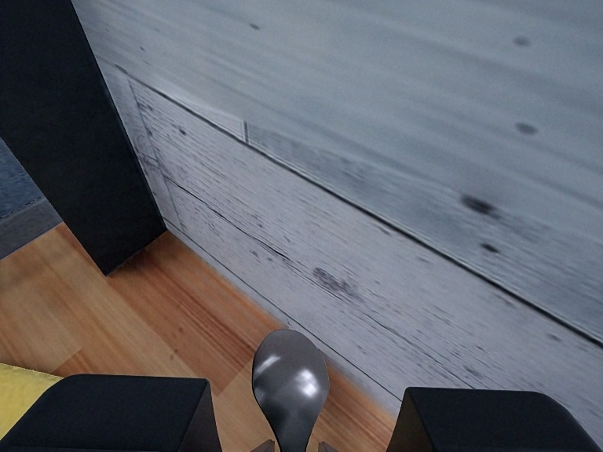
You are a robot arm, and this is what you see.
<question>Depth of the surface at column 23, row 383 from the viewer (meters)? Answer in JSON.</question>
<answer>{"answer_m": 0.176}</answer>
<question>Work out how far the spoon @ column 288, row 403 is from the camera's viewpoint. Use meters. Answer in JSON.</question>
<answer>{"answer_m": 0.141}</answer>
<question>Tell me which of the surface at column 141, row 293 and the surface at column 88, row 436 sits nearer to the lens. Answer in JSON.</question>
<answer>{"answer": "surface at column 88, row 436"}</answer>
